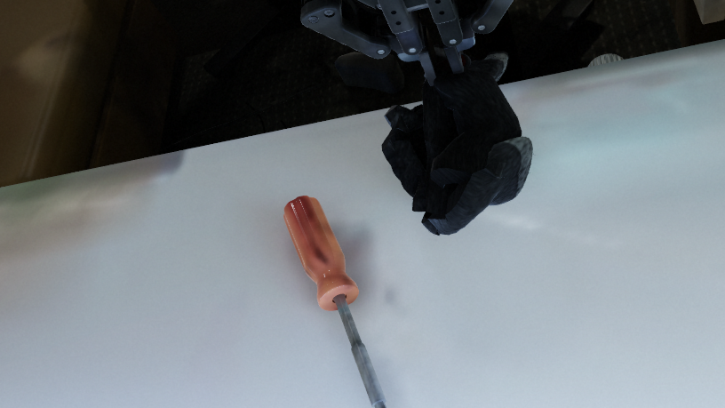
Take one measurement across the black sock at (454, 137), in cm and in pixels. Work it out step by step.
Real size ≈ 10.1 cm
Edge pixels: (436, 66), (475, 217)
Size in pixels = √((475 − 436)² + (217 − 66)²) = 156 px
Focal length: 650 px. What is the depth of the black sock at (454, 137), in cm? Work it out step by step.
Depth = focal length × real size ÷ size in pixels = 650 × 10.1 ÷ 156 = 42.1 cm
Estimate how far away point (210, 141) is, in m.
1.749
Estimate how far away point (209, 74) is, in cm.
191.6
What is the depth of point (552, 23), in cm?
146.6
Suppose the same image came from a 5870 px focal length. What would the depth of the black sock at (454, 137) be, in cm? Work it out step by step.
Depth = focal length × real size ÷ size in pixels = 5870 × 10.1 ÷ 156 = 380.0 cm
